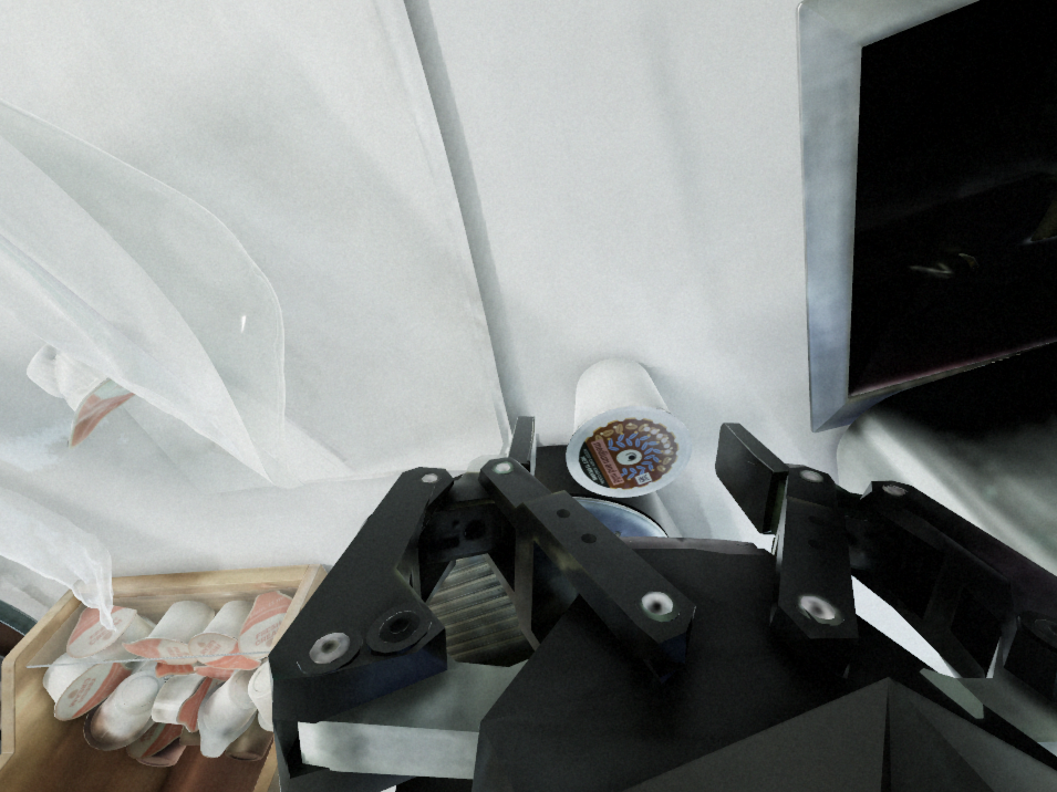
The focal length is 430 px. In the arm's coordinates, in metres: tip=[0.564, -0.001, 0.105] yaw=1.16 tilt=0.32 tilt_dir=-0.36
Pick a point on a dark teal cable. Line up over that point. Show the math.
Dark teal cable: at (12, 616)
Where the gripper would land: (608, 375)
Error right in the picture ≈ -0.386 m
Error up in the picture ≈ -0.202 m
Picture right, in the arm's axes = (cos(yaw), sin(yaw)) = (cos(1.16), sin(1.16)) = (0.399, 0.917)
Picture up, in the arm's axes = (-sin(yaw), cos(yaw)) = (-0.917, 0.399)
Move = error right × picture right + error up × picture up = -0.386 × (0.399, 0.917) + (-0.202) × (-0.917, 0.399) = (0.031, -0.435) m
New position = tip + move = (0.564, -0.001) + (0.031, -0.435) = (0.595, -0.436) m
Length of the move = √(0.031² + (-0.435)²) = 0.436 m
Lined up before moving (within 0.02 m)? 0.436 ≥ 0.02, so no
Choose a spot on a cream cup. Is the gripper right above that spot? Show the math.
Cream cup: at (189, 695)
Where the gripper would land: (608, 375)
Error right in the picture ≈ -0.251 m
Error up in the picture ≈ -0.221 m
Picture right, in the arm's axes = (cos(yaw), sin(yaw)) = (cos(1.16), sin(1.16)) = (0.399, 0.917)
Picture up, in the arm's axes = (-sin(yaw), cos(yaw)) = (-0.917, 0.399)
Move = error right × picture right + error up × picture up = -0.251 × (0.399, 0.917) + (-0.221) × (-0.917, 0.399) = (0.103, -0.318) m
New position = tip + move = (0.564, -0.001) + (0.103, -0.318) = (0.667, -0.319) m
Length of the move = √(0.103² + (-0.318)²) = 0.334 m
Lined up (within 0.02 m)? 0.334 ≥ 0.02, so no
